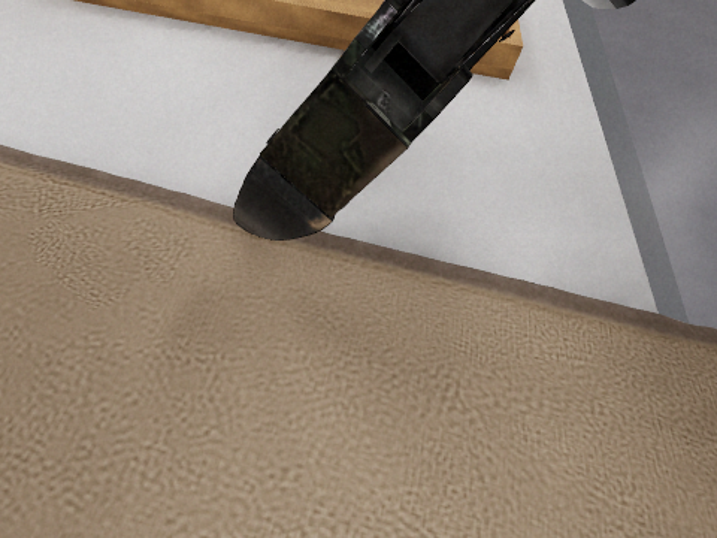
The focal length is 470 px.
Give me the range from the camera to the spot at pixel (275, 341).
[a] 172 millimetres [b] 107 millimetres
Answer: a
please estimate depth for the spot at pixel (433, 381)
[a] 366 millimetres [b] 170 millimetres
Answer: b
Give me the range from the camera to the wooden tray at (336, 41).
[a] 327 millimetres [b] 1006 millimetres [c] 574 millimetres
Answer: a
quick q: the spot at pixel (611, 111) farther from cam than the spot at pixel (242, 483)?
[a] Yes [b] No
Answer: a
